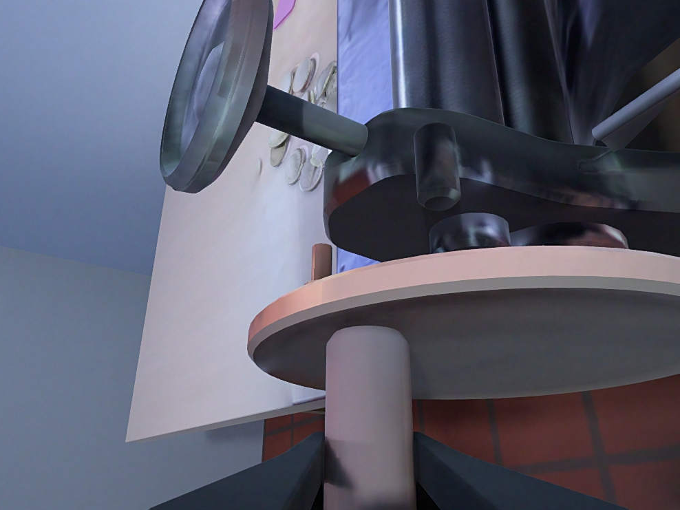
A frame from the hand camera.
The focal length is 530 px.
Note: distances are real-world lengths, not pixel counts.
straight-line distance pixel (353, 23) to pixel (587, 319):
31.1 centimeters
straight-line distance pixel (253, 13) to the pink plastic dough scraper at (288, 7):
75.5 centimeters
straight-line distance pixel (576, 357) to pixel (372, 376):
8.8 centimeters
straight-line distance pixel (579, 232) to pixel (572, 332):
5.7 centimeters
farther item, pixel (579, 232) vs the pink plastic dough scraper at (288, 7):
the pink plastic dough scraper at (288, 7)
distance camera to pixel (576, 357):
18.1 centimeters
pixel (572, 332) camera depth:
15.3 centimeters
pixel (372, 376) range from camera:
13.1 centimeters
